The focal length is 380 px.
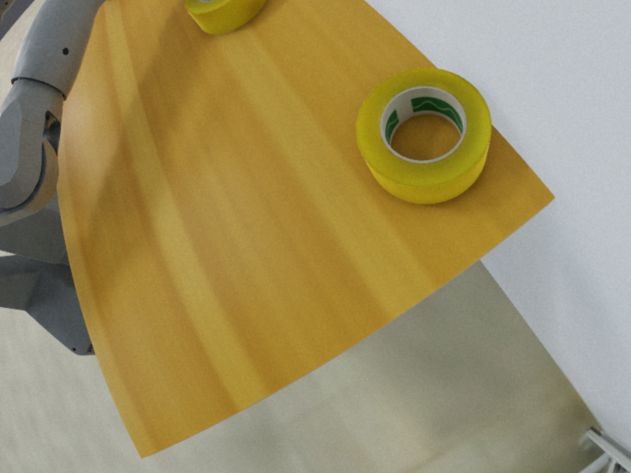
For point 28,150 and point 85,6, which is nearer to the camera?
point 28,150

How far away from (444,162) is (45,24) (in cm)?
54.0

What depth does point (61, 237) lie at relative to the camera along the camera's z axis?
879 mm

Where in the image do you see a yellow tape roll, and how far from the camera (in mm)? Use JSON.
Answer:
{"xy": [455, 97], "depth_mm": 322}

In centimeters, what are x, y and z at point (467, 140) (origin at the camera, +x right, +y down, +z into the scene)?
(13.5, -8.5, 31.1)

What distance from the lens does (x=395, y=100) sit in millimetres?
344

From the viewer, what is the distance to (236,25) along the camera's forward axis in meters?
0.502

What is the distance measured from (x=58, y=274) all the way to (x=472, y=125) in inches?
44.99

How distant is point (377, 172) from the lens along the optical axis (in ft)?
1.097

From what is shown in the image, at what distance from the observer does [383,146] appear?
336mm

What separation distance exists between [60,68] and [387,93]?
0.434m

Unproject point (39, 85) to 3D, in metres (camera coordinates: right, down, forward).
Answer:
(-0.377, -0.181, 0.385)

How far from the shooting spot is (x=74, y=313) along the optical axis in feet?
3.145

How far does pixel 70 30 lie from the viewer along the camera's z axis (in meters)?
0.395

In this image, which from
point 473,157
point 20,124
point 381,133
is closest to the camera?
point 473,157

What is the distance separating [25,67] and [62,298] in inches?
31.08

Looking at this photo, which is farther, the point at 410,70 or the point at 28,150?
the point at 28,150

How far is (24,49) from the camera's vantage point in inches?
14.40
